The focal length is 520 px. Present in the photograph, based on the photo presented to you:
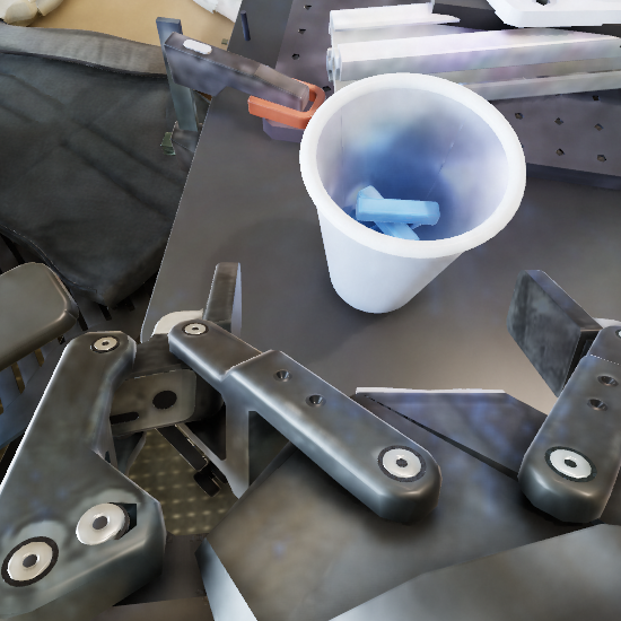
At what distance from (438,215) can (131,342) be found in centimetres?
17.8

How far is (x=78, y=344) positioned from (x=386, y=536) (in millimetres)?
72

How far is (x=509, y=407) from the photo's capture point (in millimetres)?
101

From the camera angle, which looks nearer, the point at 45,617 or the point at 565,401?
the point at 45,617

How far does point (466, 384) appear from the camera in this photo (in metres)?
0.279

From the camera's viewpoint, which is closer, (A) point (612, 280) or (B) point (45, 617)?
(B) point (45, 617)

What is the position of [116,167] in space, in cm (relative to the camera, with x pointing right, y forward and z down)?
(-22.5, 58.8, -16.6)

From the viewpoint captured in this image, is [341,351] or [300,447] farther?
[341,351]

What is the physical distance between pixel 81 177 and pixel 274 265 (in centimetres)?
38.5

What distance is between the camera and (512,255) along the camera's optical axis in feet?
1.018

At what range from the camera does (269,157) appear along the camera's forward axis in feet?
1.090

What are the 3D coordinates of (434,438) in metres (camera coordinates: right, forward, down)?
(0.022, 0.092, 0.022)

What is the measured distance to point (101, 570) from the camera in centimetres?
6.6

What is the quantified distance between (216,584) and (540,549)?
4.3cm

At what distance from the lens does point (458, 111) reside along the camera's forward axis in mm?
223

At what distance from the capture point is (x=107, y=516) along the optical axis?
0.234 ft

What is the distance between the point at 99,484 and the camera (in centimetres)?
7.6
